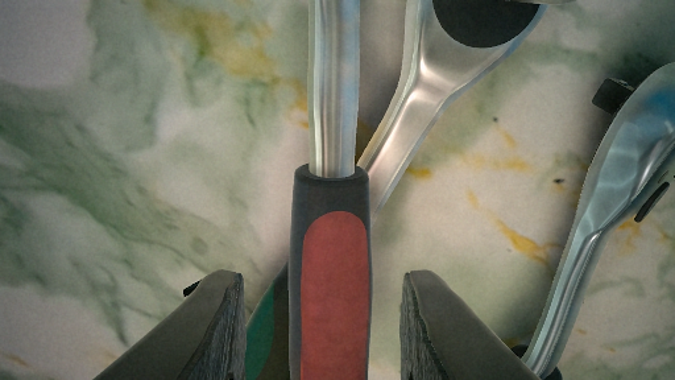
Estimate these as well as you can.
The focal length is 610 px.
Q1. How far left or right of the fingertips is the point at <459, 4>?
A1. 0.026 metres to the right

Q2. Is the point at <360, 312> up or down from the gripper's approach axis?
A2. down

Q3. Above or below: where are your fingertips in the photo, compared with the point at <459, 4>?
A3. below

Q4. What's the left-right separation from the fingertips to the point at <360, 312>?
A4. 0.007 metres to the right

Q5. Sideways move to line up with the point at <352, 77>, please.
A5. 0.005 metres to the right

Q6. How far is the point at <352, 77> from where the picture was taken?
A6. 0.118 metres

